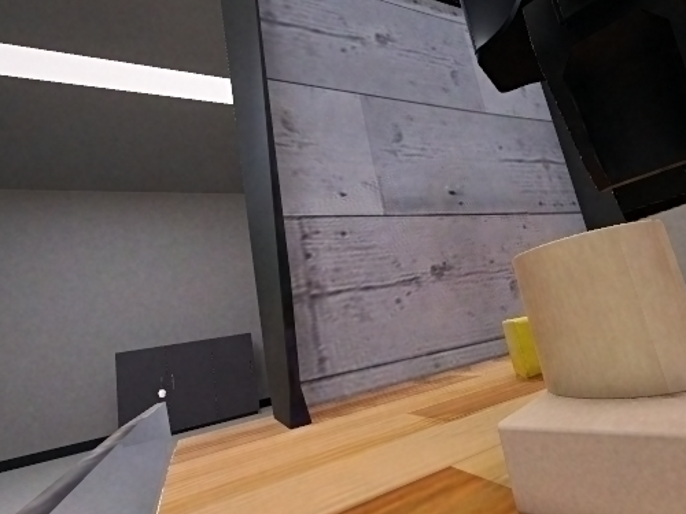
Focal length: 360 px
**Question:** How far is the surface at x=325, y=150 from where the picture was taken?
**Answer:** It's 10.6 inches away.

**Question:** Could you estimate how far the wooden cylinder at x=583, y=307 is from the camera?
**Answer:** The wooden cylinder at x=583, y=307 sits about 2.5 inches away.

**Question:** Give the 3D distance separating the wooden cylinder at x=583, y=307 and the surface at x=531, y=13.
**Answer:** Looks like 2.9 inches.

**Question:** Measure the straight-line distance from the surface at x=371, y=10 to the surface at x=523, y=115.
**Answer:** My estimate is 7.4 inches.

